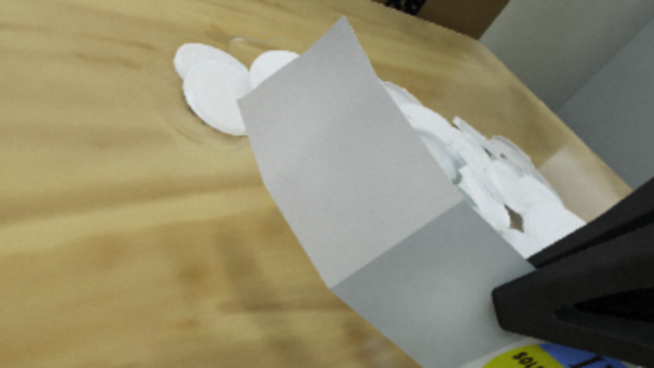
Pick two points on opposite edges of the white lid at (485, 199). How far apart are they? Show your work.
Physical size ~ 5.2 cm
Edges: (463, 166), (504, 228)
Size in the image = sqrt((504 - 463)**2 + (228 - 166)**2) = 74 px
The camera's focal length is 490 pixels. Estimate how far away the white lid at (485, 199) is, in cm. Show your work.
Distance = focal length * physical size / size in the image = 490 * 5.2 / 74 = 34.4 cm
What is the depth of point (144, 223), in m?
0.212
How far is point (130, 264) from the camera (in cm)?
19.4
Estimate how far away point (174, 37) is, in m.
0.332
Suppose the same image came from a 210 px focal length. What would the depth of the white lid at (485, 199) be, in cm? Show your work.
Distance = focal length * physical size / size in the image = 210 * 5.2 / 74 = 14.8 cm
